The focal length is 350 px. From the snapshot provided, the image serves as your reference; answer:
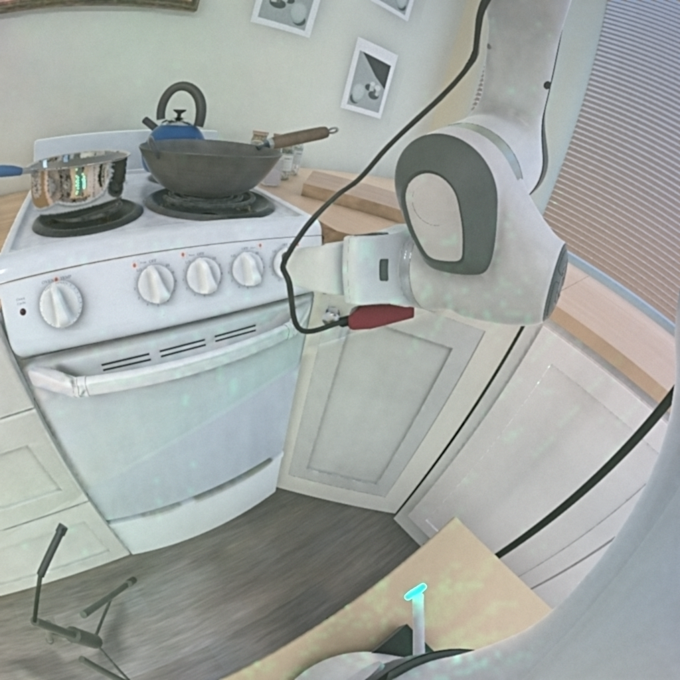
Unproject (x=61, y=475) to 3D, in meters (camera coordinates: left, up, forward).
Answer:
(0.480, -0.233, 0.428)

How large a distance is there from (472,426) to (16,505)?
1.001 metres

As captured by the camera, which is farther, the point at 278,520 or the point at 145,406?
the point at 278,520

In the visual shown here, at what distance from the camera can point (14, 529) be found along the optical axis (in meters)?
0.389

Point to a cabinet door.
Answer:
(359, 386)

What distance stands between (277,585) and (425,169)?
1.065m

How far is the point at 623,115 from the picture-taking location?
70.9 centimetres

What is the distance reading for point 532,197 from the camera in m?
1.100

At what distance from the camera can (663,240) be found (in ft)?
2.455

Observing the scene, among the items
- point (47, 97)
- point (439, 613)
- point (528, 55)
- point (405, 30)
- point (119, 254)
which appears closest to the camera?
point (528, 55)

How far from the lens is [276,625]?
72.3 centimetres

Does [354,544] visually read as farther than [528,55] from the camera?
Yes

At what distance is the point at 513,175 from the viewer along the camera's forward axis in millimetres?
210

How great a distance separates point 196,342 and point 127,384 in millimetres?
130

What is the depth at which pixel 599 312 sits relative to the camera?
63.0 centimetres

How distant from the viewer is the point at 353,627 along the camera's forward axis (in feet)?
0.765

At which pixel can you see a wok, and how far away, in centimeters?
[183,164], 43.6 centimeters

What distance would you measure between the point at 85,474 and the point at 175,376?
313mm

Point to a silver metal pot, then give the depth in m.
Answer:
(103,184), 0.365 m

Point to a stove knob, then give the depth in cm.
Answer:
(151, 289), 39.7 cm

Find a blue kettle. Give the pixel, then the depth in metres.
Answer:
[192, 89], 0.573 metres

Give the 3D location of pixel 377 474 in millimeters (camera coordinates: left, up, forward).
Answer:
(-115, -414, 1007)
